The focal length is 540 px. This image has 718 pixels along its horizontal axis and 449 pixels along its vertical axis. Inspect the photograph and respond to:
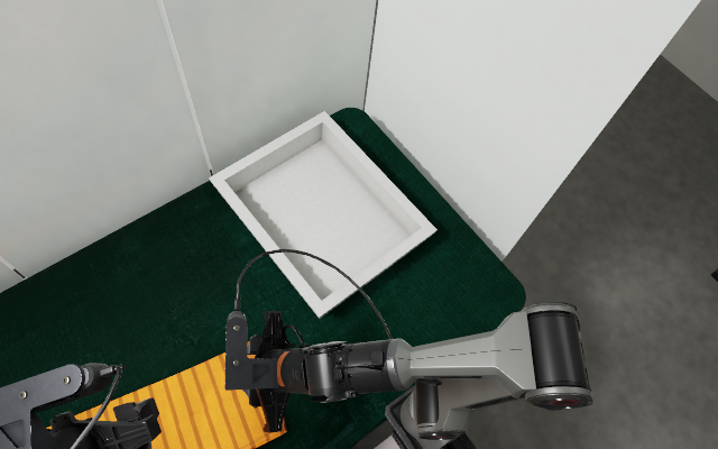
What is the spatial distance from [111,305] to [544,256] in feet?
4.902

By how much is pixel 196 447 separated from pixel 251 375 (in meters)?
0.323

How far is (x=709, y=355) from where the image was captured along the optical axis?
1.860 metres

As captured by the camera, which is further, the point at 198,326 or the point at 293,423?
the point at 198,326

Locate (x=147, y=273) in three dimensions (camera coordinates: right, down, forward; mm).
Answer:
(-414, 95, 1065)

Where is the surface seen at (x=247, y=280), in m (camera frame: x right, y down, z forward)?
(-0.220, 0.110, 1.074)

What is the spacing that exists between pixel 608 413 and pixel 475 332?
38.44 inches

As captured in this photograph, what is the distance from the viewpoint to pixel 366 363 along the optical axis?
60.2 cm

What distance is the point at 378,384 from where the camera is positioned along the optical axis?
1.965 feet

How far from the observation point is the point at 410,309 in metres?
1.071

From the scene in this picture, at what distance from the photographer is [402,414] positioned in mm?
892

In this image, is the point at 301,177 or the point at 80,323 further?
the point at 301,177

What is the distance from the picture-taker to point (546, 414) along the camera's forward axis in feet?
5.667

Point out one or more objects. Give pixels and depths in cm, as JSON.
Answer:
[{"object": "tub", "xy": [340, 186], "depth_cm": 118.4}]

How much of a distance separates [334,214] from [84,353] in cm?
53.8

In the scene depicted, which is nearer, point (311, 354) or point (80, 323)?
point (311, 354)

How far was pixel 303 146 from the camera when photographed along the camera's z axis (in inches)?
47.45

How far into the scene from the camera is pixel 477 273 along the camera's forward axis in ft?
3.667
